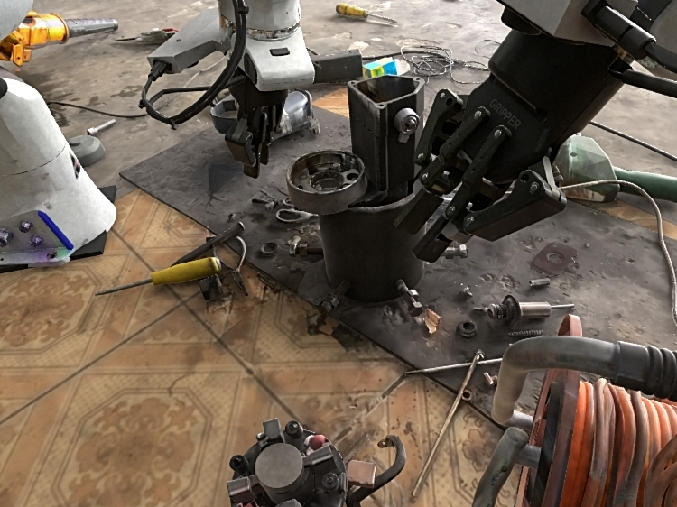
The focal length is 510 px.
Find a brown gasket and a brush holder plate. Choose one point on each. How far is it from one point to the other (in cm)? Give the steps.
Brown gasket: pixel (543, 264), depth ≈ 69.0 cm
Brush holder plate: pixel (245, 502), depth ≈ 33.4 cm
Gap across the image ≈ 36.7 cm
Depth gap = 69.0 − 33.4 = 35.6 cm
Total distance = √(gap across the image² + depth gap²) = √(36.7² + 35.6²) = 51.1 cm
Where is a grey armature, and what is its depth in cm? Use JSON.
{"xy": [282, 463], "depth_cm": 31.4}
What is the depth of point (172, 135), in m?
1.010
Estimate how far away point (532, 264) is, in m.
0.691
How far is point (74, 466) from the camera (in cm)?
54.7
